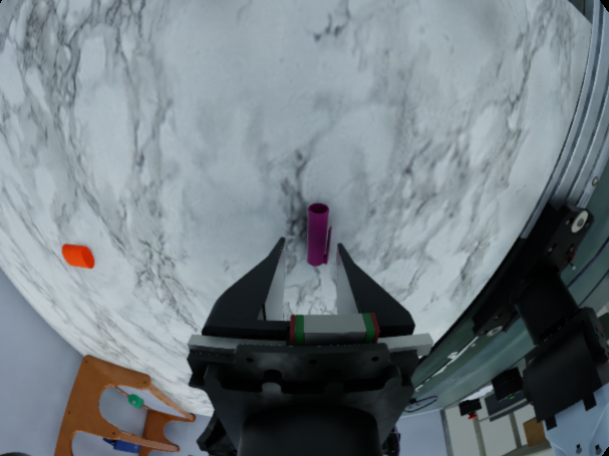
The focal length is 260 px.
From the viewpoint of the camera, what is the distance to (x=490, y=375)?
0.516 meters

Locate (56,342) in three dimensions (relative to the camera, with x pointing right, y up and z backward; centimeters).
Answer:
(-55.2, -25.5, -34.8)

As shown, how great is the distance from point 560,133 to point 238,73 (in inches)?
8.94

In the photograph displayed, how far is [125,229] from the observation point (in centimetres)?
17.2

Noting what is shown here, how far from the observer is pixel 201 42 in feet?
0.323

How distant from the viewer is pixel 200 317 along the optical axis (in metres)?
0.249

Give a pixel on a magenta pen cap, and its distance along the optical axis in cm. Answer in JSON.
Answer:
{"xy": [320, 233], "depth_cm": 16.0}

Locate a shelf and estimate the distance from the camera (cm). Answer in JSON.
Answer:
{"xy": [82, 391], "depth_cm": 33.2}

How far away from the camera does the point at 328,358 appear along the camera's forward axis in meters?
0.073

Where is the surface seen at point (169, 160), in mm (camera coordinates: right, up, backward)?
(-82, 41, -139)

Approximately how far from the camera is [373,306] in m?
0.101

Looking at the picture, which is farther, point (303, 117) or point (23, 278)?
point (23, 278)

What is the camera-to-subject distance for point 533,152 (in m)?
0.132

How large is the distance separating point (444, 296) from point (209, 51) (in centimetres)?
27.9

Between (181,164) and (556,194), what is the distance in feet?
1.014

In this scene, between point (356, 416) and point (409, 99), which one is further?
point (409, 99)

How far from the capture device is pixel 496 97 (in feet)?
0.368

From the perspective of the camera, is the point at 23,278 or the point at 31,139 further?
the point at 23,278

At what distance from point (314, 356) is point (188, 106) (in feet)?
0.434
